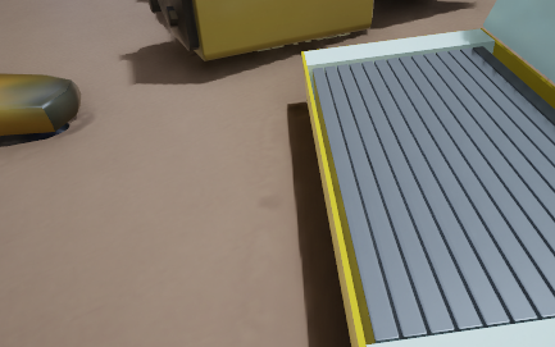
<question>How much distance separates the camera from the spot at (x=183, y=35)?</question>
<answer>172 mm.</answer>
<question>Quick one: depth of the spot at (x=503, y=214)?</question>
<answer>70 mm.</answer>
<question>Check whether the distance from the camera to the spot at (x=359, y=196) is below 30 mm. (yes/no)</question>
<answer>No.</answer>
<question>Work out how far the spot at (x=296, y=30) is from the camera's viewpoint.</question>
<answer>185 mm.</answer>
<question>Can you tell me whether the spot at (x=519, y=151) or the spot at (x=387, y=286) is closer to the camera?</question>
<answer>The spot at (x=387, y=286).</answer>
